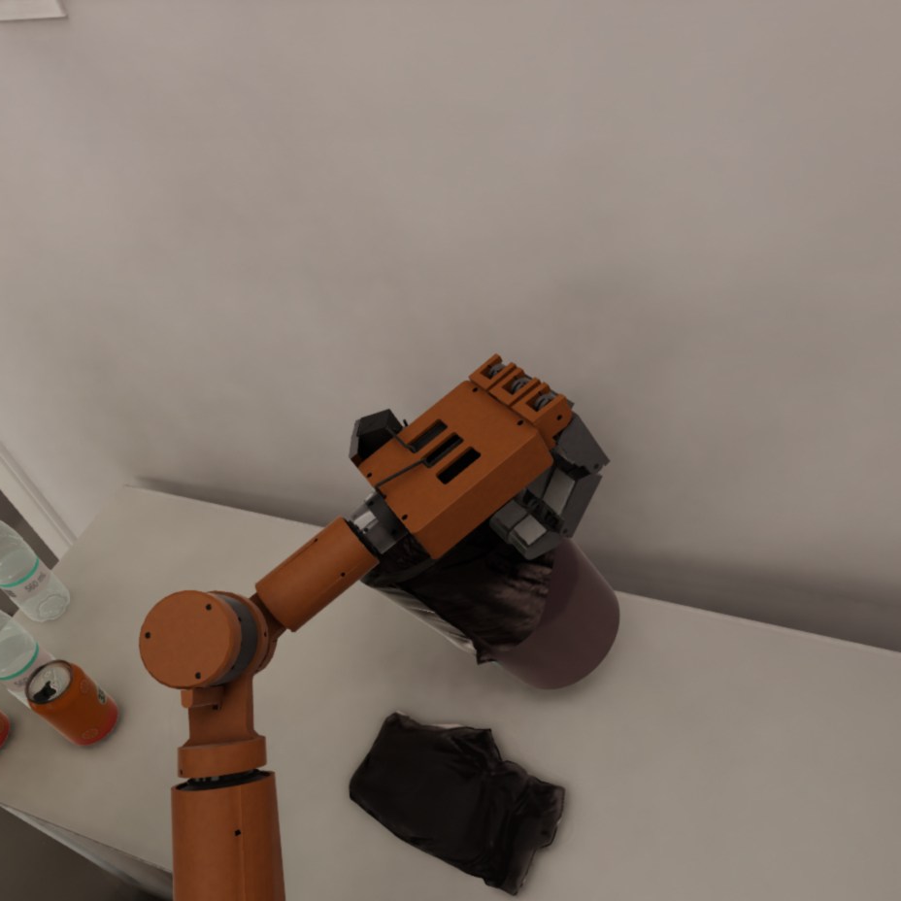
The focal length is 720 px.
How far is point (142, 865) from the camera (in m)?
1.026
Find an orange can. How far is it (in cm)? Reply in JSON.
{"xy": [61, 686], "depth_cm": 83.4}
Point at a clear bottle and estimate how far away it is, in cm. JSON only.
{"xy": [49, 599], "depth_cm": 101.4}
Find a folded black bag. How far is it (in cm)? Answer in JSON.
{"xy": [492, 825], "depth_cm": 77.5}
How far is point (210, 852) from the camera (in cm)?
47.5
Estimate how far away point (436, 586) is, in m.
0.684
